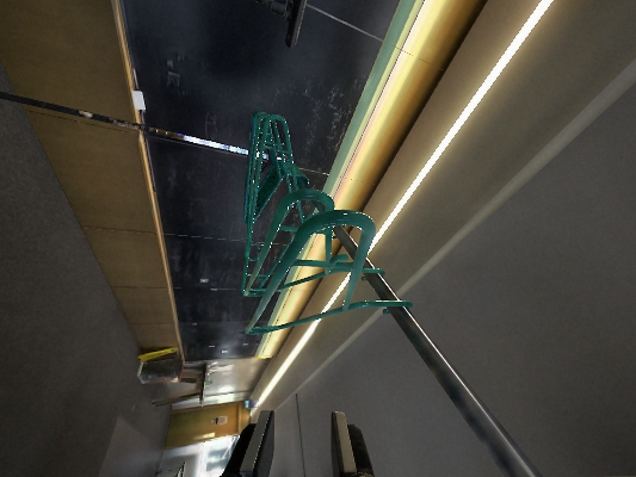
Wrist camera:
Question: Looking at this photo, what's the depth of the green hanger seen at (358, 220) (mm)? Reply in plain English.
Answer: In camera coordinates, the green hanger seen at (358, 220) has a depth of 115 mm.

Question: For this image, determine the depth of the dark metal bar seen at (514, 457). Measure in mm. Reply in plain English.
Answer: From the viewpoint of this photo, the dark metal bar seen at (514, 457) is 197 mm away.

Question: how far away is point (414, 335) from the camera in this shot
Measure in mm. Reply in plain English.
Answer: Point (414, 335) appears at a camera distance of 300 mm.

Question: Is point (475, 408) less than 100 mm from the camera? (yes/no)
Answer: no

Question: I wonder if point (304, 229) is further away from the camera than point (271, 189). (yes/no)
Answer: no

